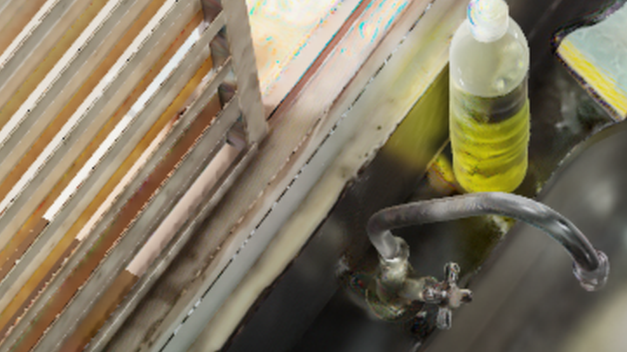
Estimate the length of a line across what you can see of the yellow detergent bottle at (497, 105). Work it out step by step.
Physical span ≈ 5.4 cm
Endpoints: (449, 105), (529, 105)
Span in the image = 529 − 449 = 80 px
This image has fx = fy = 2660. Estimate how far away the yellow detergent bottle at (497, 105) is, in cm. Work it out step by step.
Depth = focal length × physical span / span in the image = 2660 × 5.4 / 80 = 179.6 cm
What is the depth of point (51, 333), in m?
1.58
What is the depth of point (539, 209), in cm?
160.8
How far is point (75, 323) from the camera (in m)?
1.65
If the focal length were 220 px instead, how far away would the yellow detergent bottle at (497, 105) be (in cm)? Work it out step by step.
Depth = focal length × physical span / span in the image = 220 × 5.4 / 80 = 14.8 cm
